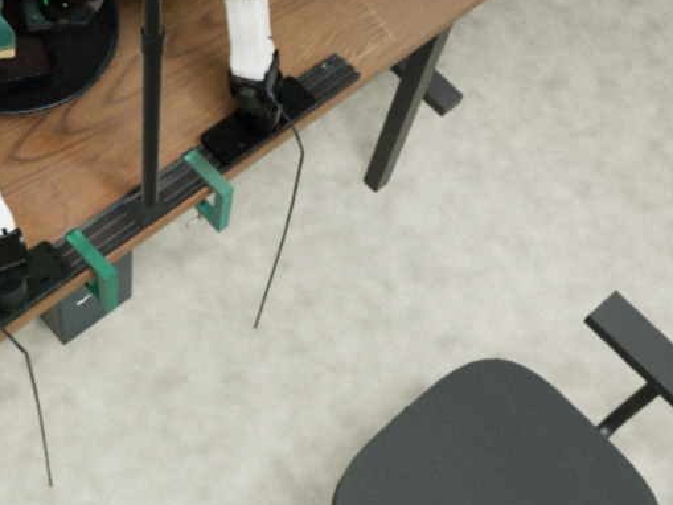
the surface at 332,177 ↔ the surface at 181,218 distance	1.3 ft
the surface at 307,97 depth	6.0 ft
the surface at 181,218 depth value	8.4 ft
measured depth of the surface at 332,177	8.8 ft
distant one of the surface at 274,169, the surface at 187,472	The surface at 274,169
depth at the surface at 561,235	8.9 ft
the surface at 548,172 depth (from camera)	9.2 ft
